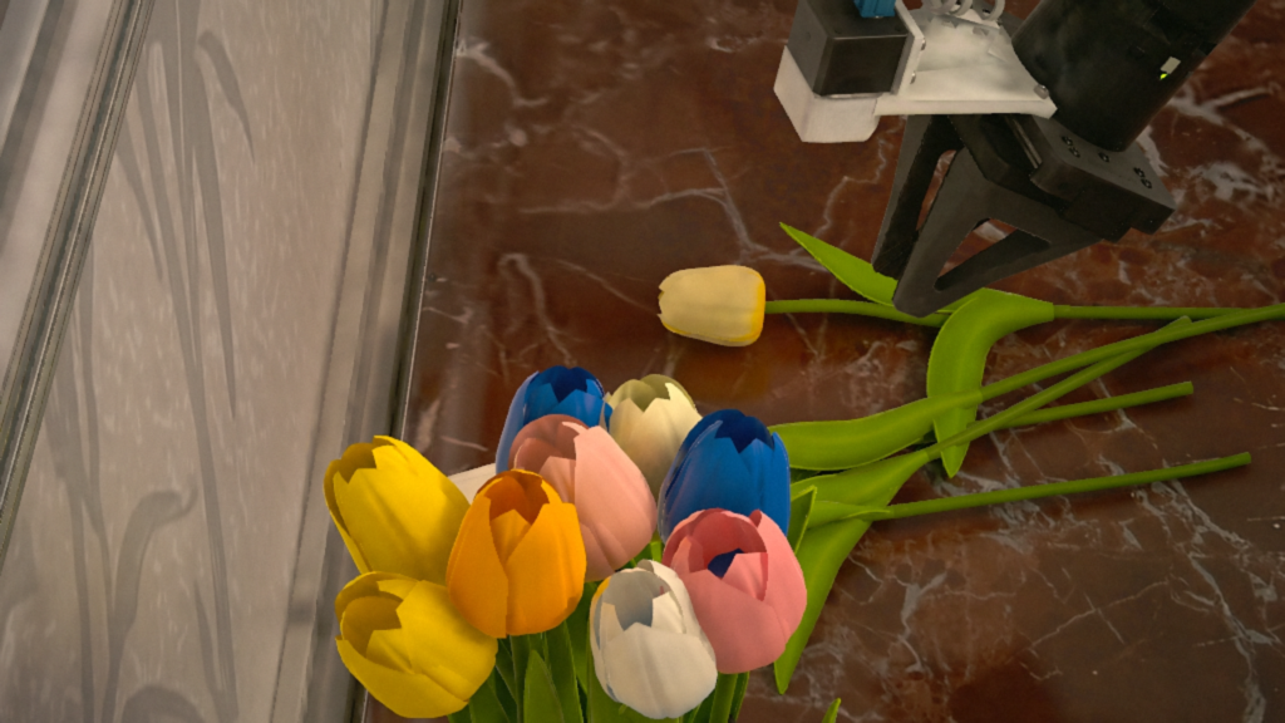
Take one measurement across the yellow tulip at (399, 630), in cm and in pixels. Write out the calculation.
Physical size: about 4.4 cm
Edges: (350, 581), (469, 700)
Apparent size = sqrt((469 - 350)^2 + (700 - 581)^2) = 168 px
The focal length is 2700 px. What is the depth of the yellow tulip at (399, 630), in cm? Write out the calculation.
Distance from the camera = focal length * physical size / apparent size = 2700 * 4.4 / 168 = 70.7 cm
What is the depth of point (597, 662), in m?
0.691
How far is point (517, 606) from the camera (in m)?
0.682
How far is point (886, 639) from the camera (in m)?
1.065
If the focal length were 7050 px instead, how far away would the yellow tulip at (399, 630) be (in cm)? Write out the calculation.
Distance from the camera = focal length * physical size / apparent size = 7050 * 4.4 / 168 = 184.6 cm
